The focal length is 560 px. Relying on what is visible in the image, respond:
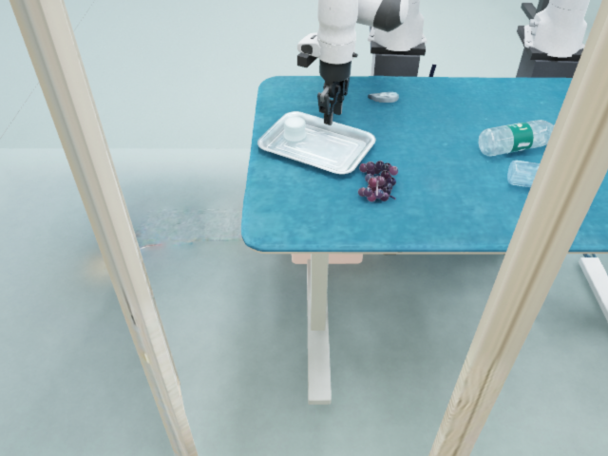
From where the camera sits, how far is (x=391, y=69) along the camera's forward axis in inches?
69.54

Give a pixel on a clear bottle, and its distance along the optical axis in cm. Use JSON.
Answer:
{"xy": [541, 128], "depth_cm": 132.9}

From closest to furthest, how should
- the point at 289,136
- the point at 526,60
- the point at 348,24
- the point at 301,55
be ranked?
1. the point at 348,24
2. the point at 301,55
3. the point at 289,136
4. the point at 526,60

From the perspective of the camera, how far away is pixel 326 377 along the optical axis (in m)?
1.72

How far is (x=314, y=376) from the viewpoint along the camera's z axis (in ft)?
5.65

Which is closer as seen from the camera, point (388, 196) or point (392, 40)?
point (388, 196)

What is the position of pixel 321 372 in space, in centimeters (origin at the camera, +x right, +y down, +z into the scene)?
(5.5, 45.0, 173.2)

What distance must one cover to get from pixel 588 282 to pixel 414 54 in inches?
41.97

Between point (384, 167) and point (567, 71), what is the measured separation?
2.884 ft

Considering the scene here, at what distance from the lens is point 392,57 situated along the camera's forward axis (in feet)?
5.70

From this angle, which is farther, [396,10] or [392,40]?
[392,40]

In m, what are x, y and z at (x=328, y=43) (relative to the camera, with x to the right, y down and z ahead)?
(0.054, -0.408, 1.229)

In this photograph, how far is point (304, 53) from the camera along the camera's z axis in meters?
1.29

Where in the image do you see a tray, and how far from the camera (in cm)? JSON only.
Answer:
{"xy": [335, 156], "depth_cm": 134.7}

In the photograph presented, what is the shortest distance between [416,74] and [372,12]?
583 mm

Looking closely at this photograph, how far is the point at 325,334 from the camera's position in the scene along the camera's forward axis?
1835 millimetres

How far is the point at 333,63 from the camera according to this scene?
125.7cm

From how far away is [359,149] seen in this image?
4.484 ft

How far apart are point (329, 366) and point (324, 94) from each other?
0.87 m
